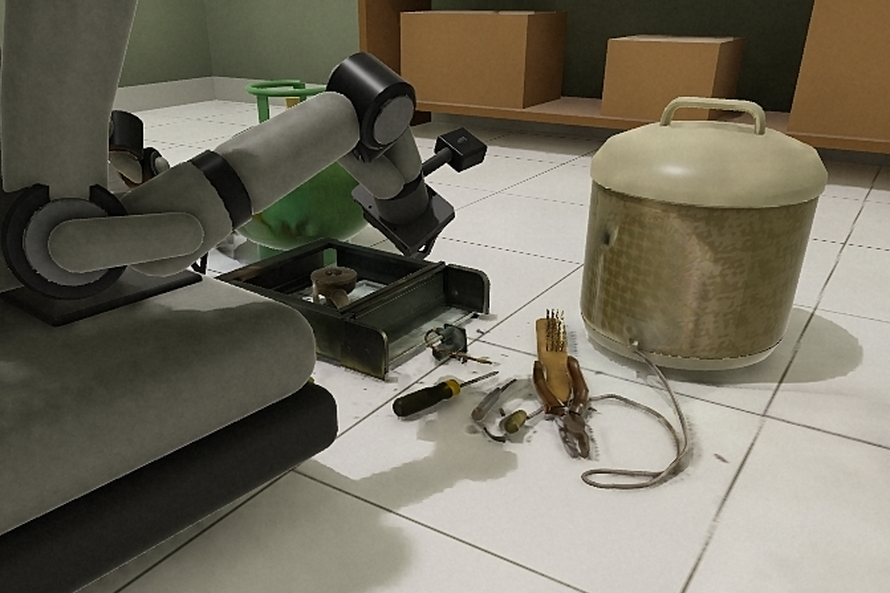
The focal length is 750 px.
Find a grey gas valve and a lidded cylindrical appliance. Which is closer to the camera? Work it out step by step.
Grey gas valve: pixel (450, 337), depth ~ 103.3 cm
Lidded cylindrical appliance: pixel (678, 231), depth ~ 89.0 cm
Comparison: 89.0 < 103.3
Closer: lidded cylindrical appliance
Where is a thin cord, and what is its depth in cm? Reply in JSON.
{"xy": [677, 461], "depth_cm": 79.1}
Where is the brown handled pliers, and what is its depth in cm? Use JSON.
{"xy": [572, 415], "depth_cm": 87.6}
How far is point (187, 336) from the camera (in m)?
0.614
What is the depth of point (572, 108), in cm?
230.0
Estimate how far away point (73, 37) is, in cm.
47.0
